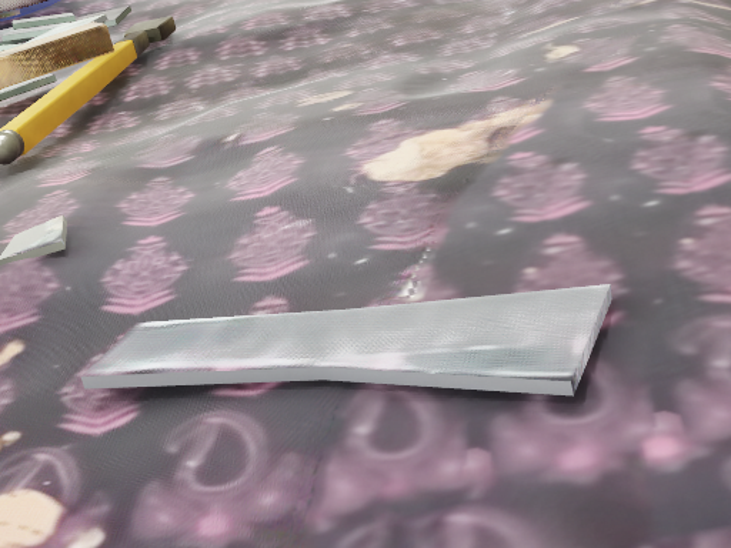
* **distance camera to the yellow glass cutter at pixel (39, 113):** 54.1 cm
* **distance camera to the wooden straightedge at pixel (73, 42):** 61.2 cm
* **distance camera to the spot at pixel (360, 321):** 32.4 cm
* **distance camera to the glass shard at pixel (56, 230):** 42.4 cm
